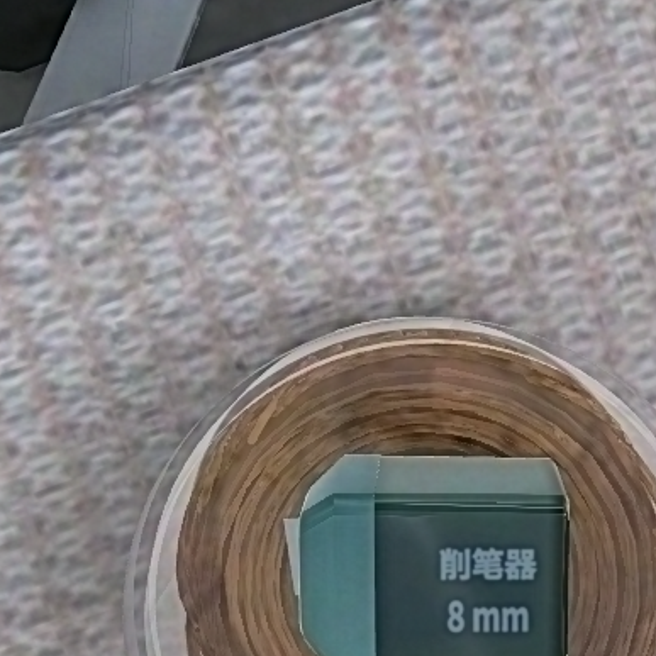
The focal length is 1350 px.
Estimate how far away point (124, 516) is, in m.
0.257
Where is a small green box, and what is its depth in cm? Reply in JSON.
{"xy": [448, 544], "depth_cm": 16.5}
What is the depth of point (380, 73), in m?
0.243
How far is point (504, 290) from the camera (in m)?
0.250
